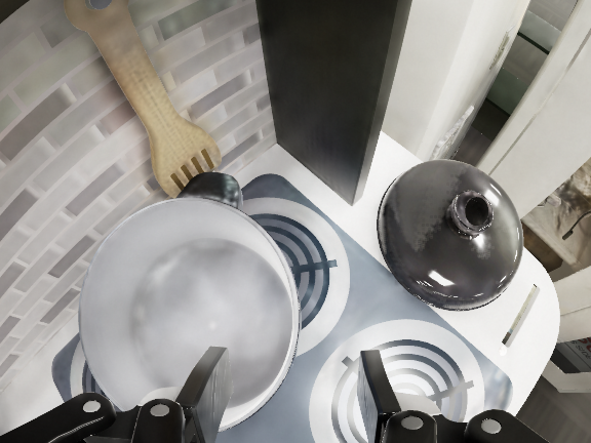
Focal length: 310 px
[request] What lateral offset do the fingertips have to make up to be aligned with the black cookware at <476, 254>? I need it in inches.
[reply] 4.5in right.
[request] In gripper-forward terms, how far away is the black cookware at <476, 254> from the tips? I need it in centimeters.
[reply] About 8.0cm.
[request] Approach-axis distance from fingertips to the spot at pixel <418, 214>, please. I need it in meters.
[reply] About 0.096m.
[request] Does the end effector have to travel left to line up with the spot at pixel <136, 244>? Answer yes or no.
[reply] Yes.
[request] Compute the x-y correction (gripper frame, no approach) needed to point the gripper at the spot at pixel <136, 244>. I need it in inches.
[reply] 4.1in left; 1.3in up.
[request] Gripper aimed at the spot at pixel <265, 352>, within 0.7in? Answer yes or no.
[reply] No.
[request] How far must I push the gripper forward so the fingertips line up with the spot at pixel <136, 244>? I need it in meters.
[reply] About 0.066m.
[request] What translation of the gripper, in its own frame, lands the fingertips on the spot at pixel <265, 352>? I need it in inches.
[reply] 1.0in left; 1.3in down; 2.7in forward.
